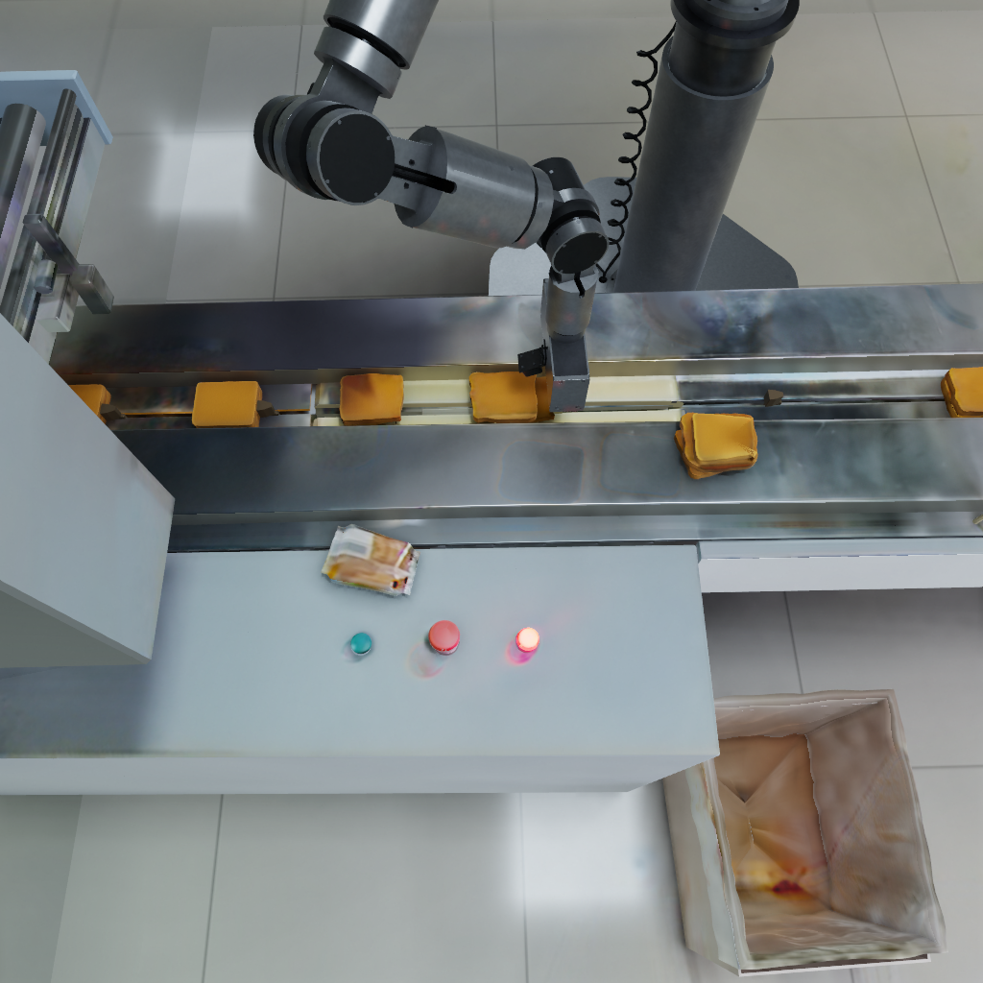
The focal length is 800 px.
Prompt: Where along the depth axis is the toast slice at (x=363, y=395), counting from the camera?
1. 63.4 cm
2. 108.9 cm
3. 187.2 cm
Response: 2

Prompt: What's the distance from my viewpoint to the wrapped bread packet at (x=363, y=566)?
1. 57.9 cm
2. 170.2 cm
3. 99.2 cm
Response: 3

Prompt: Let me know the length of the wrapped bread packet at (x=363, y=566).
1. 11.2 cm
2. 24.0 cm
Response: 1

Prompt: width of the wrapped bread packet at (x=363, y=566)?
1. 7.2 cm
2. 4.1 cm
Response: 1

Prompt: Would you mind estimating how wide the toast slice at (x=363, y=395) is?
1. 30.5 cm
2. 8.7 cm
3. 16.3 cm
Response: 2

